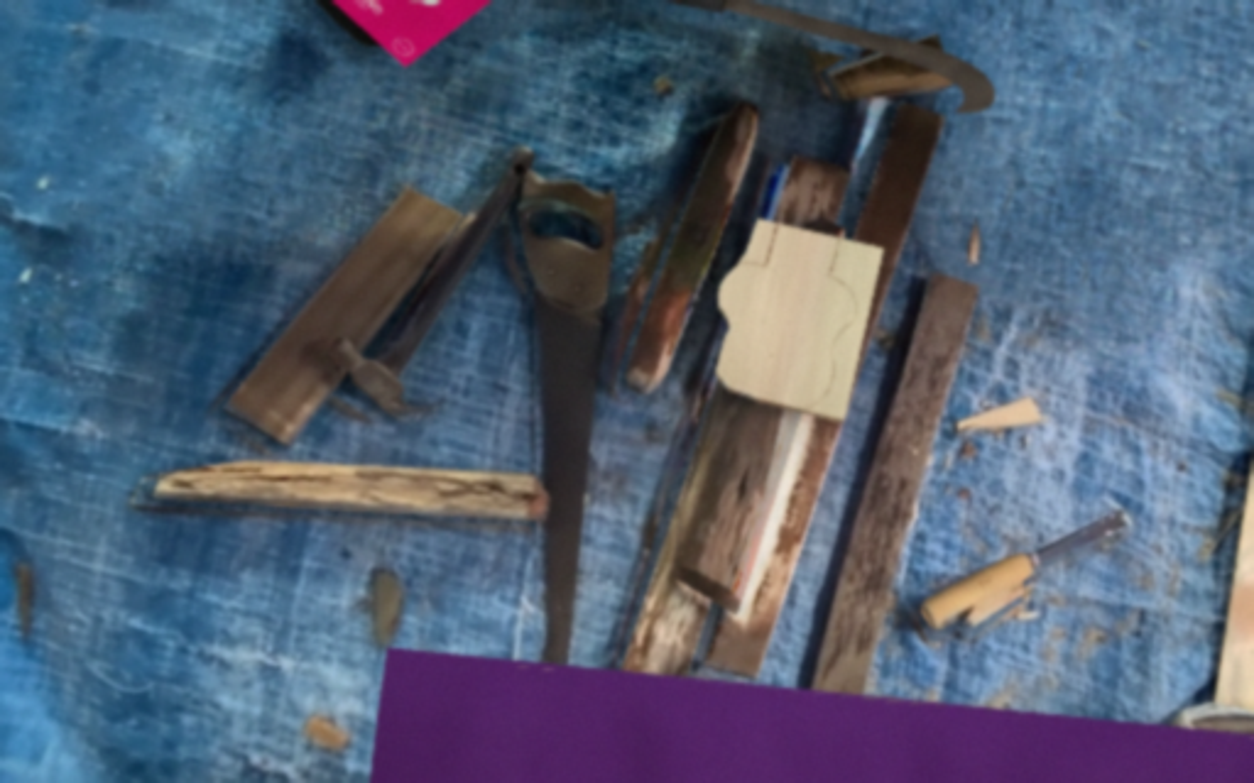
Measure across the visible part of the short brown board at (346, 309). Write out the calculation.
True size ≈ 28.8 cm
Edges: (254, 430), (431, 200)
Size in pixels = √((431 − 254)² + (430 − 200)²) = 290 px
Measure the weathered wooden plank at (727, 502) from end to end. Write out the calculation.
True size ≈ 19.1 cm
Edges: (699, 591), (759, 402)
Size in pixels = √((759 − 699)² + (591 − 402)²) = 198 px
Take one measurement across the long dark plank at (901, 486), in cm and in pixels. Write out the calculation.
True size ≈ 5.1 cm
Edges: (874, 479), (925, 493)
Size in pixels = √((925 − 874)² + (493 − 479)²) = 53 px
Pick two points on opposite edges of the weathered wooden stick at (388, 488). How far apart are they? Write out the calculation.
True size ≈ 37.4 cm
Edges: (159, 476), (548, 497)
Size in pixels = √((548 − 159)² + (497 − 476)²) = 390 px
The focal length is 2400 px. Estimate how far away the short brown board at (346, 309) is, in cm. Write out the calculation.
Depth = focal length × true size ÷ size in pixels = 2400 × 28.8 ÷ 290 = 238.3 cm
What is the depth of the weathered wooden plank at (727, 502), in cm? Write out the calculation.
Depth = focal length × true size ÷ size in pixels = 2400 × 19.1 ÷ 198 = 231.5 cm
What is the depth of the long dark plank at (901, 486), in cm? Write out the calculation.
Depth = focal length × true size ÷ size in pixels = 2400 × 5.1 ÷ 53 = 230.9 cm
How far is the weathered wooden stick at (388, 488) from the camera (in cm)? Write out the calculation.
Depth = focal length × true size ÷ size in pixels = 2400 × 37.4 ÷ 390 = 230.2 cm
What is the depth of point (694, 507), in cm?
229.0
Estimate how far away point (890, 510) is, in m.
2.319
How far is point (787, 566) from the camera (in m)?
2.303
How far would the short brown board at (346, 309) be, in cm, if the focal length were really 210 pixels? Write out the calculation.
Depth = focal length × true size ÷ size in pixels = 210 × 28.8 ÷ 290 = 20.9 cm
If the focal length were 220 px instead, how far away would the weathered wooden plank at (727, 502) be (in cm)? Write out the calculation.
Depth = focal length × true size ÷ size in pixels = 220 × 19.1 ÷ 198 = 21.2 cm
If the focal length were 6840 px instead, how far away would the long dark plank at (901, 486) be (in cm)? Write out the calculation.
Depth = focal length × true size ÷ size in pixels = 6840 × 5.1 ÷ 53 = 658.2 cm
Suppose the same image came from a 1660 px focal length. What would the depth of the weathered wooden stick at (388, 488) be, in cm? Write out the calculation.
Depth = focal length × true size ÷ size in pixels = 1660 × 37.4 ÷ 390 = 159.2 cm
